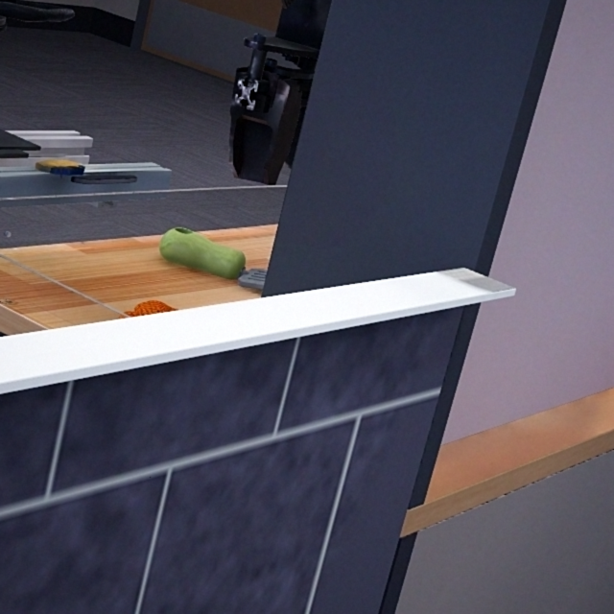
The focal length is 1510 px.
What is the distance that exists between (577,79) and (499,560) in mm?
211

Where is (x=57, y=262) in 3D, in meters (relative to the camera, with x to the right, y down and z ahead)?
(-0.127, -0.023, 0.768)

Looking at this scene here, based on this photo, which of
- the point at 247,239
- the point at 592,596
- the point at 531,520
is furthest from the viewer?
the point at 247,239

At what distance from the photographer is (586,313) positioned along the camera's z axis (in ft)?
2.373

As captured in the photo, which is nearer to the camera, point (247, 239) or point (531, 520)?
point (531, 520)

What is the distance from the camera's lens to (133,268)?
791 mm

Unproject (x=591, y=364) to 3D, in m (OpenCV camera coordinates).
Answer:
(0.141, 0.028, 0.752)

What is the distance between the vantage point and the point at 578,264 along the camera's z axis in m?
0.694

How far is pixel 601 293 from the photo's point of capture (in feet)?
2.391

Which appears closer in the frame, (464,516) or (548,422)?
(464,516)

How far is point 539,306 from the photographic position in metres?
0.676

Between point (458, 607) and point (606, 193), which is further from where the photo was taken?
point (606, 193)

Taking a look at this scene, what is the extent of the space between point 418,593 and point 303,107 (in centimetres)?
26.8

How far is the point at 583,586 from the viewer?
77.0cm

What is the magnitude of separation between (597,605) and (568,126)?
0.952 ft

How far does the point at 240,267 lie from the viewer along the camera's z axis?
31.98 inches

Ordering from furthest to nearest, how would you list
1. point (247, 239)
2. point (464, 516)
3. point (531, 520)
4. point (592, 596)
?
1. point (247, 239)
2. point (592, 596)
3. point (531, 520)
4. point (464, 516)

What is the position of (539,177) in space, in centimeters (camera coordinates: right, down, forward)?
(9.7, -5.4, 62.9)

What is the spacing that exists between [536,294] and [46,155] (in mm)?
479

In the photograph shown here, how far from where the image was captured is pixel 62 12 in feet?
3.050

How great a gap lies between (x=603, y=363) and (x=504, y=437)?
0.377 ft

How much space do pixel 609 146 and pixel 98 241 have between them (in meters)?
0.292

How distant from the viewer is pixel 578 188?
2.178ft
